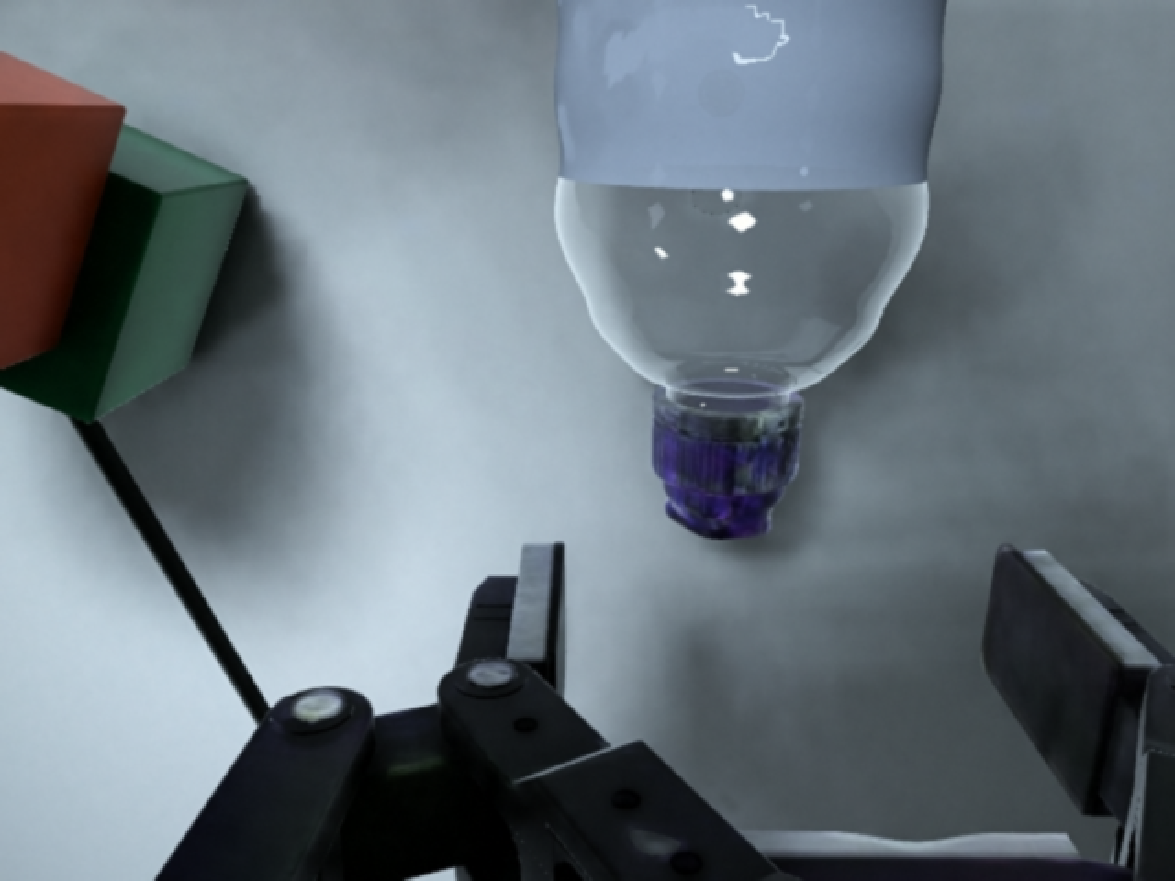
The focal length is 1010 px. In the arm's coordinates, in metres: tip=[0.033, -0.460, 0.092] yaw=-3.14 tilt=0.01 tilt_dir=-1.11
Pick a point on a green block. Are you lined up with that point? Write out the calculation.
Green block: pixel (138, 256)
Where the gripper would land: (738, 494)
Gap right in the picture ≈ -0.117 m
Gap up in the picture ≈ 0.047 m
Picture right, in the arm's axes = (cos(yaw), sin(yaw)) = (cos(-3.14), sin(-3.14)) = (-1.000, -0.002)
Picture up, in the arm's axes = (-sin(yaw), cos(yaw)) = (0.002, -1.000)
Move = gap right × picture right + gap up × picture up = -0.117 × (-1.000, -0.002) + 0.047 × (0.002, -1.000) = (0.117, -0.047) m
Goal = tip + move = (0.033, -0.460) + (0.117, -0.047) = (0.150, -0.507) m
Distance to move = √(0.117² + (-0.047)²) = 0.126 m
Lined up (within 0.02 m)? 0.126 ≥ 0.02, so no
